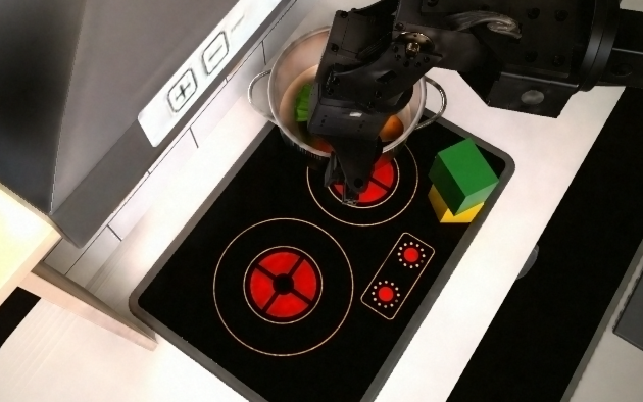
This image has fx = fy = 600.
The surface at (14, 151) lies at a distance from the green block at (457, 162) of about 29.6 cm.
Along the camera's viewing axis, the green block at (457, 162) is 41.1 cm out.
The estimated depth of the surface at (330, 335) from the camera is 44.6 cm.
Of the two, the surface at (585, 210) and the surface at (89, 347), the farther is the surface at (585, 210).
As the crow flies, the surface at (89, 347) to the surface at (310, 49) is 29.3 cm.
